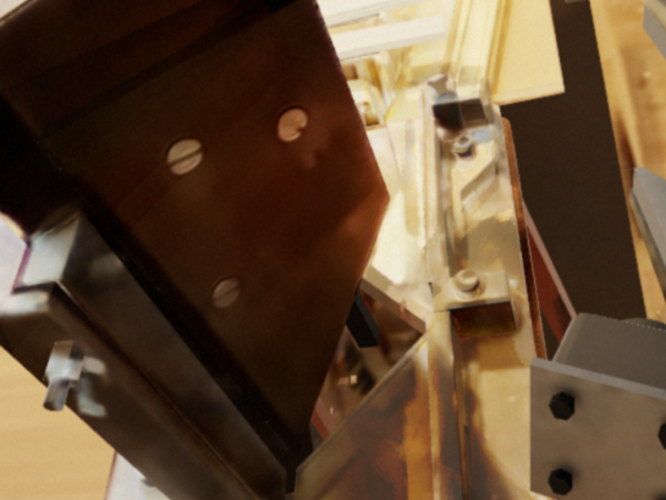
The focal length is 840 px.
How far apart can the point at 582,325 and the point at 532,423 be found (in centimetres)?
1.8

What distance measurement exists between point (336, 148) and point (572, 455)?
23.8cm

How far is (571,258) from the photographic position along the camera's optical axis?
1.568 m

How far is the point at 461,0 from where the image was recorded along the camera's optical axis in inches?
32.51

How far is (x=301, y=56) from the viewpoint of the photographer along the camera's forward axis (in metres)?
0.315

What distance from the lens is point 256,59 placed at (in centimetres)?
30.2

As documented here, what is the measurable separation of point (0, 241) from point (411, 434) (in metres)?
0.245

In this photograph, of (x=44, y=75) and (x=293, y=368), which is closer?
(x=44, y=75)

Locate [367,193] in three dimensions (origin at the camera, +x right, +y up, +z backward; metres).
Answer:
(0.016, 0.026, -0.386)

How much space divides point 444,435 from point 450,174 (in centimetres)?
19.1

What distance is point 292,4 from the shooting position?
0.982 feet

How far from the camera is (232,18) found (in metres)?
0.286

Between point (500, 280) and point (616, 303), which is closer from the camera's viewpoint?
point (500, 280)

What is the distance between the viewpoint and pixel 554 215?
163.5 cm

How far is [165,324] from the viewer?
13.62 inches

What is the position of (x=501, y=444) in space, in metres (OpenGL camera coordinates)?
(0.087, -0.099, -0.437)

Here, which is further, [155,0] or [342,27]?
[342,27]
